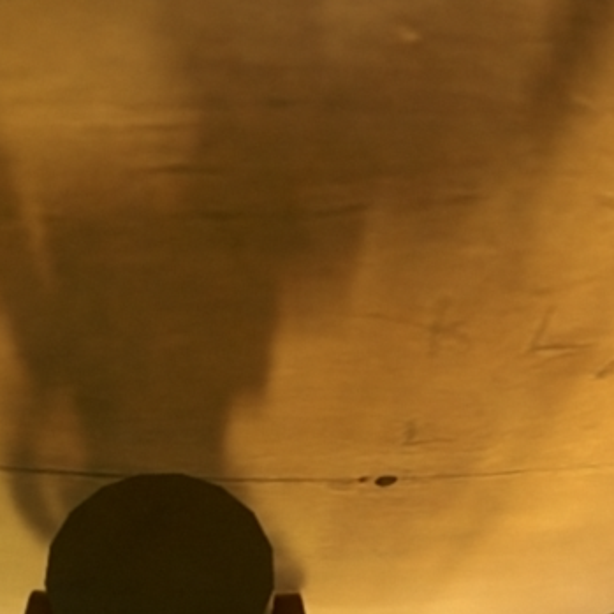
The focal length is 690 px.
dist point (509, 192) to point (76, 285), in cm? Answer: 5.9 cm.
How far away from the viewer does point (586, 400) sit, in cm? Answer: 12.0 cm.
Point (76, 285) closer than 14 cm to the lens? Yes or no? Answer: Yes.
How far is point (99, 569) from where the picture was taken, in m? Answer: 0.069 m.
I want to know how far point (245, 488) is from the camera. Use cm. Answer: 13.1 cm.
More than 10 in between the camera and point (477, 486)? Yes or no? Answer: No.
